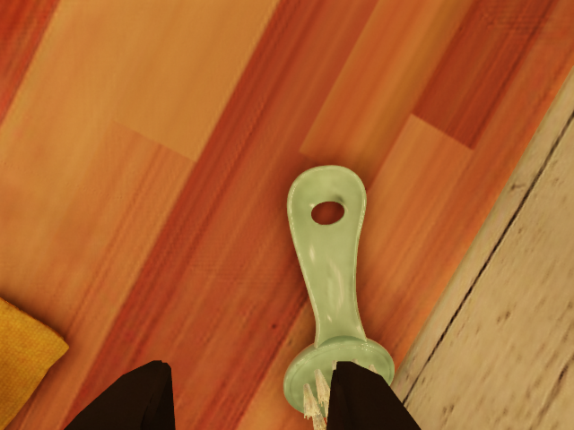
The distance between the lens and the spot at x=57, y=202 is 17cm.
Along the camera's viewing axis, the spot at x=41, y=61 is 17cm out.
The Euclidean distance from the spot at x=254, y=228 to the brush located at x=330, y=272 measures 3cm.
